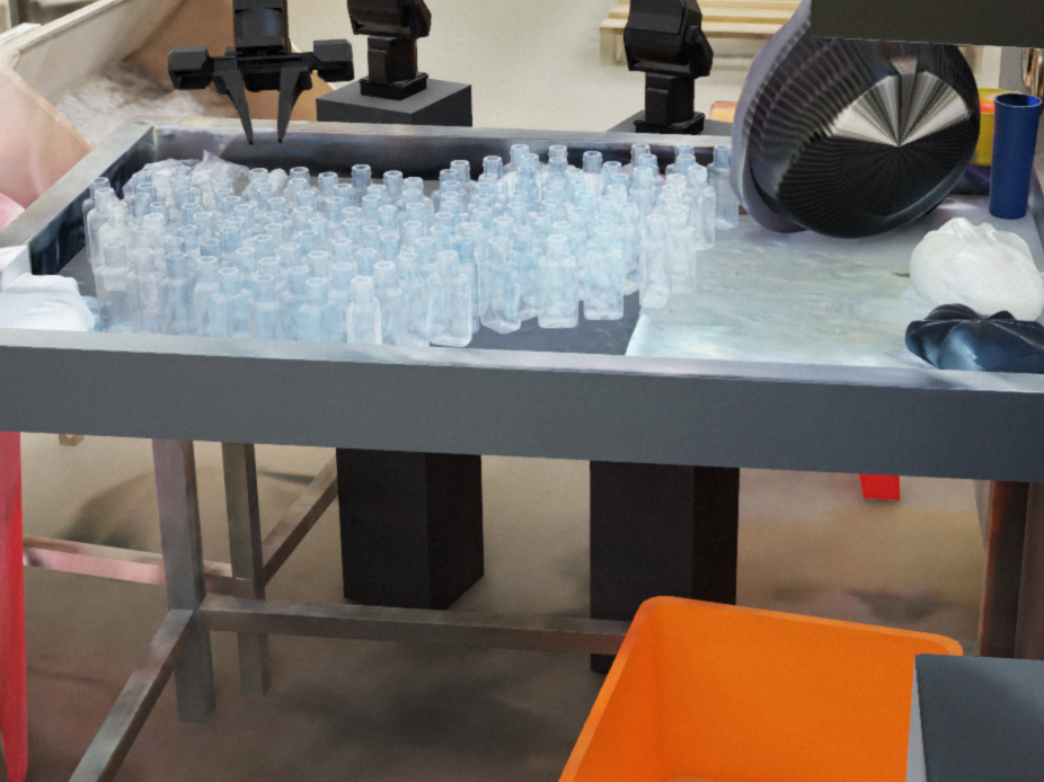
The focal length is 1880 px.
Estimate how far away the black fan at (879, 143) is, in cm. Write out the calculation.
Real size ≈ 22.8 cm
Edge pixels: (742, 87), (960, 177)
Size in the image = √((960 - 742)² + (177 - 87)²) = 236 px
Distance from the camera = focal length · real size / size in the image = 1880 · 22.8 / 236 = 181.6 cm
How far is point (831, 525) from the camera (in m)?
2.753
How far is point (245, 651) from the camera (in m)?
2.338
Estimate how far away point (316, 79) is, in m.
2.620
